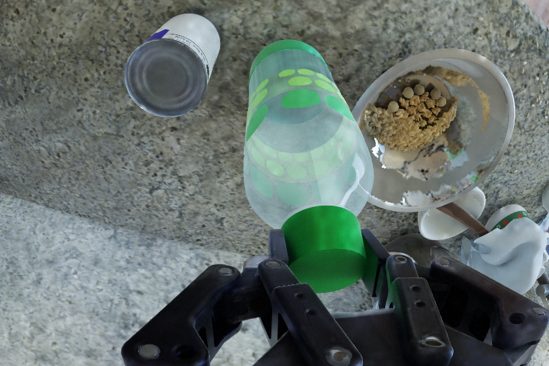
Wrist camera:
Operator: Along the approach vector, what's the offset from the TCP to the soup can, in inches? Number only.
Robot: 4.1
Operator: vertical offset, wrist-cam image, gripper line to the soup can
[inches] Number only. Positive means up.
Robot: 4.6
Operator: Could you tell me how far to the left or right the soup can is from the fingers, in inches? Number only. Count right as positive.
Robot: -4.2
